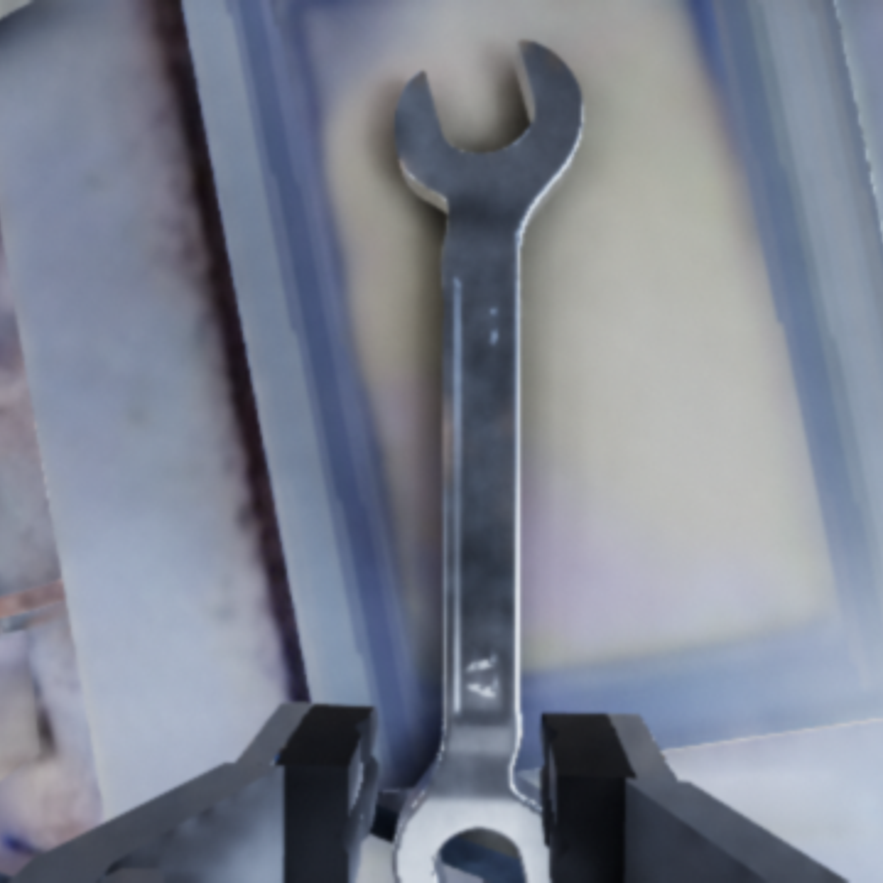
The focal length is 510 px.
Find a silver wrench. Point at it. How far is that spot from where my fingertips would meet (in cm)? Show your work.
Where the fingertips would meet: at (458, 747), depth ≈ 8.1 cm
Silver wrench: at (491, 209), depth ≈ 10.3 cm
Forward = object depth − fingertip depth = 10.3 − 8.1 = 2.2 cm
Right of the fingertips ≈ 0.7 cm
Down from the fingertips ≈ -9.6 cm
Distance = √(forward² + right² + down²) = √(2.2² + 0.7² + (-9.6)²) = 9.9 cm
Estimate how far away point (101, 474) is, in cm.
12.3
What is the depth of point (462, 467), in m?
0.104
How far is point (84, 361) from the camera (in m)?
0.124
